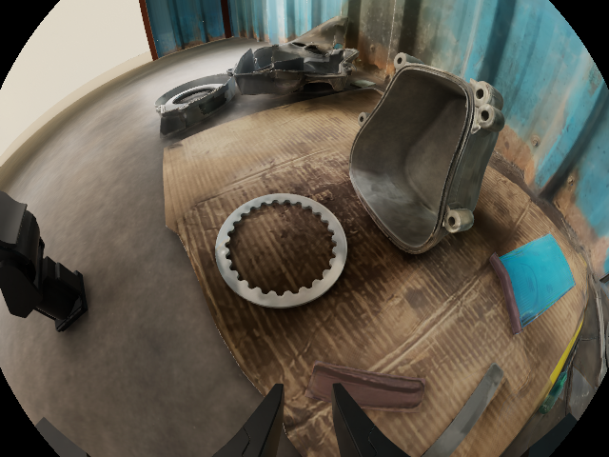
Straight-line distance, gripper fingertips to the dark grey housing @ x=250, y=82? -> approx. 0.431 m
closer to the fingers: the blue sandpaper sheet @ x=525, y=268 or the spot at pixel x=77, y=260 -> the blue sandpaper sheet @ x=525, y=268
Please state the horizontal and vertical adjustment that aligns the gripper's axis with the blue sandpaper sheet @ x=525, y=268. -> right 0.263 m and up 0.019 m
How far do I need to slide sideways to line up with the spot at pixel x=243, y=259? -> left 0.060 m
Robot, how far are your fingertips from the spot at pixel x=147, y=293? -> approx. 0.196 m
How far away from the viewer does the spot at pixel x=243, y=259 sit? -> approx. 0.211 m
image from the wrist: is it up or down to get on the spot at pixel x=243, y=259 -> up
